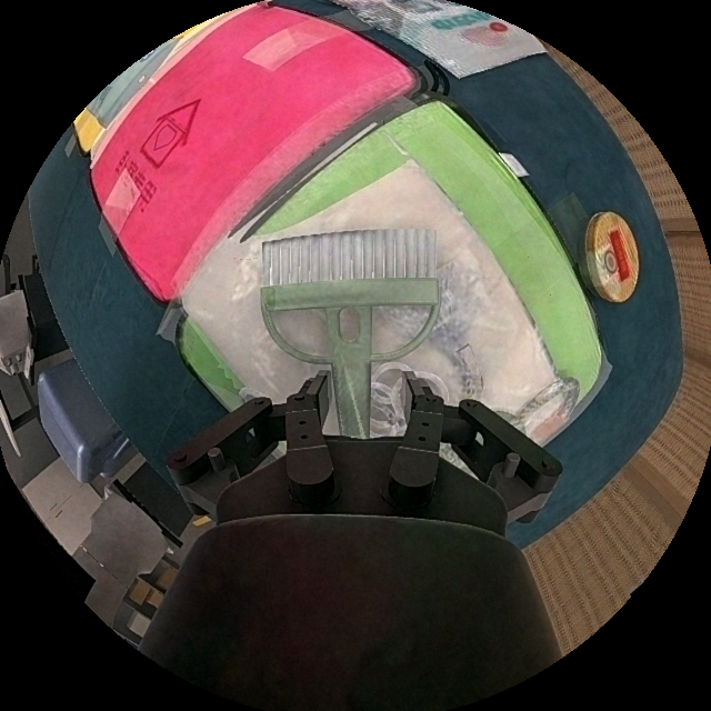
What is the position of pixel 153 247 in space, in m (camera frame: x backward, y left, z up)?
(-0.152, 0.171, 0.092)

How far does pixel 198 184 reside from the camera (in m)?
0.136

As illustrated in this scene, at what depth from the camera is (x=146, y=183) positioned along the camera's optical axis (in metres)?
0.133

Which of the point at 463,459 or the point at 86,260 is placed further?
the point at 86,260

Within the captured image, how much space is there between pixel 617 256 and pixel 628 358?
13.0cm

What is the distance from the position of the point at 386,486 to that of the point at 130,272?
26.7cm

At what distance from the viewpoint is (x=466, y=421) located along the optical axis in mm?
102

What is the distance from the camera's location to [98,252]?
0.155m

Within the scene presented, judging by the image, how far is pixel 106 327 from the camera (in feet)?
0.588

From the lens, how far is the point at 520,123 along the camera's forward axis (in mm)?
111

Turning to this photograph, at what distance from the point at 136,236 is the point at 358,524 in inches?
10.45

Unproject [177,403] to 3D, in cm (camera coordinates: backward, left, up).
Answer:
(-19.7, 17.1, -4.6)

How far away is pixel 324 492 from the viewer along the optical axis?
0.057 metres

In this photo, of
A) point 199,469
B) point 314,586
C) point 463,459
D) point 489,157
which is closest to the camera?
point 314,586

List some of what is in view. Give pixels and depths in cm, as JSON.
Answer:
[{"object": "clear bag", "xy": [390, 289], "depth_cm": 13.3}, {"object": "round tin", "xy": [580, 258], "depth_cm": 13.5}]

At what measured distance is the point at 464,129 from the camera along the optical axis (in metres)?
0.117

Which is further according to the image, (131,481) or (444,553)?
(131,481)
